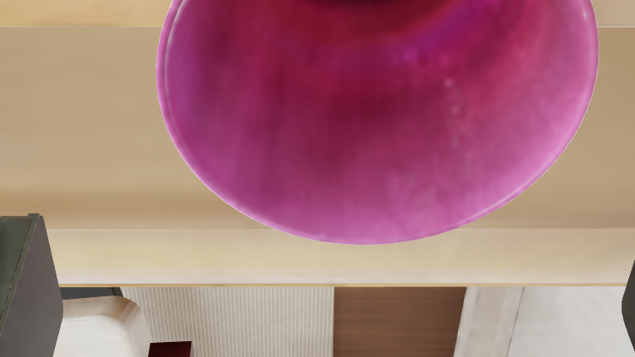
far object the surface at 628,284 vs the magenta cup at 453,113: the magenta cup at 453,113
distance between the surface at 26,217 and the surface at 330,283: 259mm
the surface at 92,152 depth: 416mm
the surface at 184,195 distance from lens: 395mm
